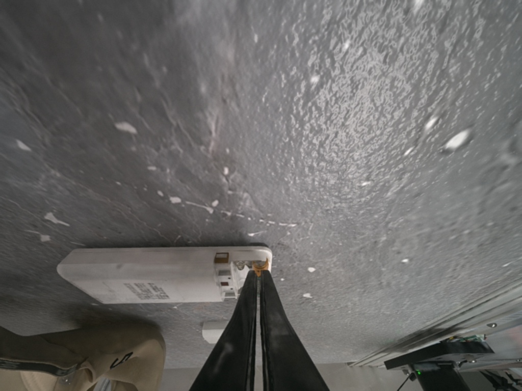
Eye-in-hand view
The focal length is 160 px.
Sighting down the gripper, is the point at (221,171) within 1 inch of that line? Answer yes or no. -> No.
Up or down, in the image from the gripper's camera, to point the fingers at the point at (135,378)? -> down
How far does the hand need to go straight ahead to be even with the point at (280,277) in inches? Round it. Digits only. -> 1
In order to align with the point at (135,378), should the arm translate left or right? -> left
Horizontally speaking, is the point at (280,277) right of the tool tip? Answer yes or no. -> Yes.
